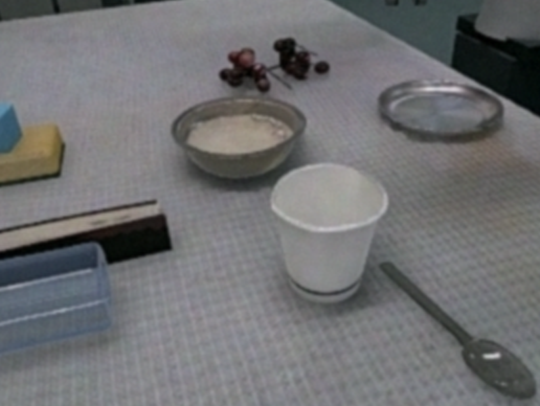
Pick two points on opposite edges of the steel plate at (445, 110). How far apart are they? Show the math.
Physical size ≈ 13.9 cm
Edge pixels: (379, 107), (503, 107)
Size in the image = 503 - 379 = 124 px
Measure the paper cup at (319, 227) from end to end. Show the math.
Physical size ≈ 9.5 cm
Edge pixels: (296, 291), (342, 165)
Size in the image = √((342 - 296)² + (291 - 165)²) = 134 px
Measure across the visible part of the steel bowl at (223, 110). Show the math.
Physical size ≈ 12.3 cm
Edge pixels: (172, 136), (300, 136)
Size in the image = 300 - 172 = 128 px
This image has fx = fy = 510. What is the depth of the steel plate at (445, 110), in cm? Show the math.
Depth = focal length · physical size / size in the image = 510 · 13.9 / 124 = 57.2 cm
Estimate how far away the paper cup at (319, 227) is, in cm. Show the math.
Depth = focal length · physical size / size in the image = 510 · 9.5 / 134 = 36.2 cm
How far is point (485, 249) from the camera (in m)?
0.397
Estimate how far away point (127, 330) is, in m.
0.346
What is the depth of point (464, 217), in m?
0.432
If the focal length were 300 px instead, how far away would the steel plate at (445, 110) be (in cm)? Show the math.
Depth = focal length · physical size / size in the image = 300 · 13.9 / 124 = 33.6 cm
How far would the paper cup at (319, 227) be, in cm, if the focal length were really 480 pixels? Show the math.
Depth = focal length · physical size / size in the image = 480 · 9.5 / 134 = 34.0 cm
